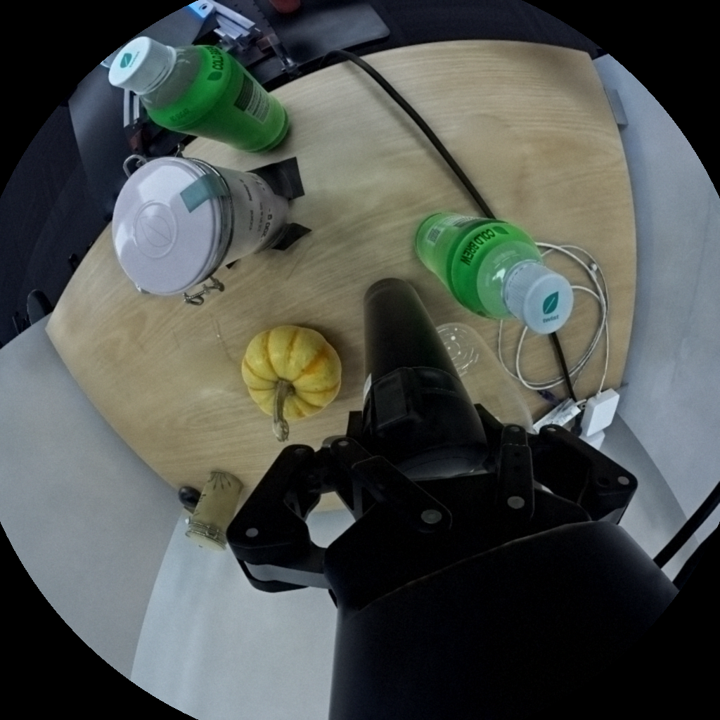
is the olive green canister at (x=204, y=532) nearer to camera compared to the green bottle at (x=491, y=250)
(yes/no)
No
depth from camera for the spot at (x=124, y=485)
Measure in inches. Digits only.
19
I need the depth offset of the spot at (x=595, y=368) relative to the spot at (x=502, y=109), please. Measure in inches. Digits only.
7
What distance separates the spot at (x=130, y=294) from the camera (inches)? Digits only.
12
which of the white canister at (x=181, y=244) and the yellow pumpkin at (x=275, y=372) does the camera see from farther away
yellow pumpkin
what is distance of the spot at (x=526, y=215) to the camera
Measure in inches. Digits only.
10
